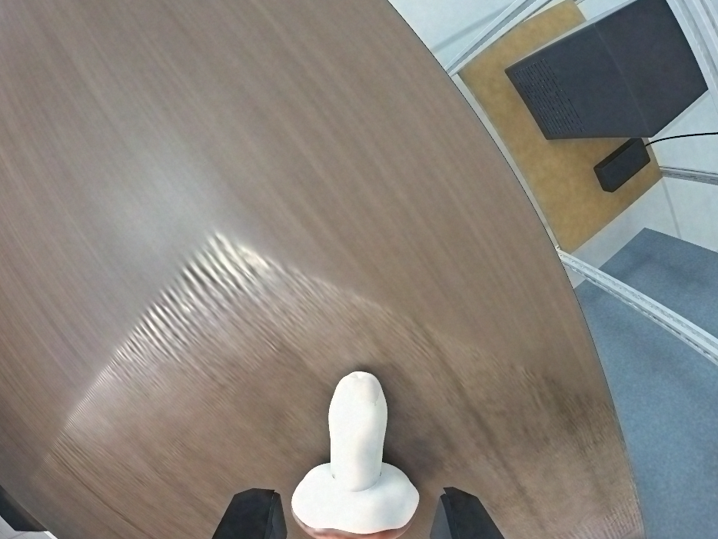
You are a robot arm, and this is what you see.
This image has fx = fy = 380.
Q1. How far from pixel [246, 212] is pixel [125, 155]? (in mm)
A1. 55

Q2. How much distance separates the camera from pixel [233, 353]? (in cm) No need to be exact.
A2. 14

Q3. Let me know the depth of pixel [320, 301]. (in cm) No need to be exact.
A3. 14

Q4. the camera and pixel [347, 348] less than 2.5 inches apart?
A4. no

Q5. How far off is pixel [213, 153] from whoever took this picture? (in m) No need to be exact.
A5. 0.12

